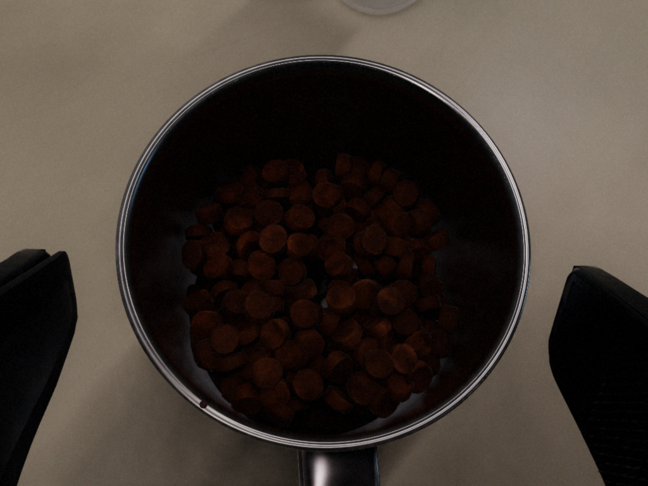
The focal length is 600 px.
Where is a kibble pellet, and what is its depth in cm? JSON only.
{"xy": [374, 243], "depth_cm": 15.1}
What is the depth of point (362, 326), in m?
0.150
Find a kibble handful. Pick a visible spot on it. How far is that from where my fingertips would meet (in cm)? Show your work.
Where the fingertips would meet: at (318, 295), depth ≈ 12.4 cm
Kibble handful: at (354, 207), depth ≈ 15.7 cm
Ahead = object depth - fingertip depth = 15.7 - 12.4 = 3.3 cm
Right of the fingertips ≈ 0.9 cm
Down from the fingertips ≈ -2.0 cm
Distance = √(ahead² + right² + down²) = √(3.3² + 0.9² + (-2.0)²) = 4.0 cm
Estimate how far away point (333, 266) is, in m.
0.154
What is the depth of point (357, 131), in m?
0.157
